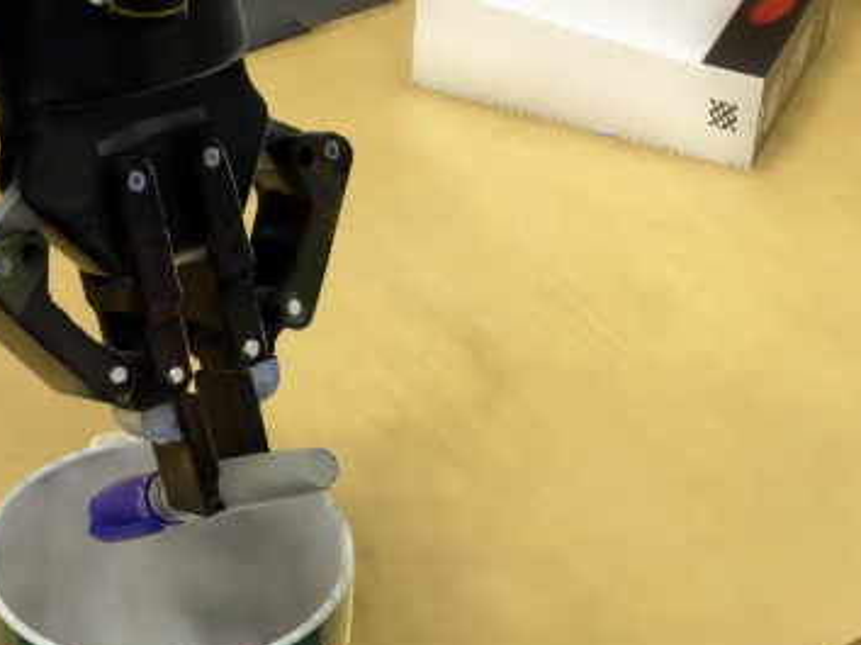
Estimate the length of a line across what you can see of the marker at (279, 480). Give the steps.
Actual size: about 1.5 cm
Edge pixels: (273, 450), (283, 500)
Size in the image = sqrt((283 - 273)^2 + (500 - 450)^2) = 51 px
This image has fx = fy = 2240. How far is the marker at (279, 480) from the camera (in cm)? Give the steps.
Distance = focal length * actual size / size in the image = 2240 * 1.5 / 51 = 65.9 cm
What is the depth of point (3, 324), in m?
0.607
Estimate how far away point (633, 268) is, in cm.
104.1
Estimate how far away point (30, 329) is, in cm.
60.2
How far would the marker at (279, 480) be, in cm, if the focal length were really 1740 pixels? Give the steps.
Distance = focal length * actual size / size in the image = 1740 * 1.5 / 51 = 51.2 cm
